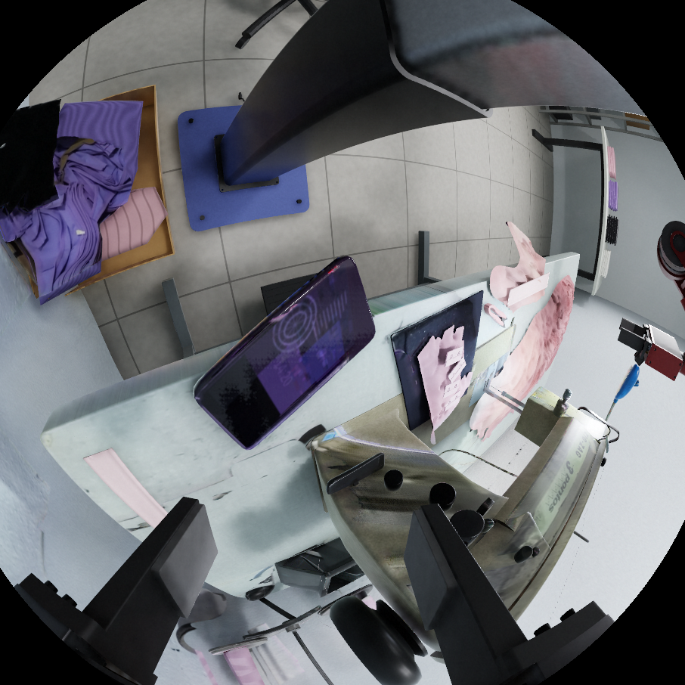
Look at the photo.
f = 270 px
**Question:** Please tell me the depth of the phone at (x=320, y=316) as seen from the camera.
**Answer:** 7.9 inches

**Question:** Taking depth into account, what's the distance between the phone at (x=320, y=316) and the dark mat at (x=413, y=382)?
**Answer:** 6.6 inches

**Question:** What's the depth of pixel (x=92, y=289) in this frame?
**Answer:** 23.3 inches

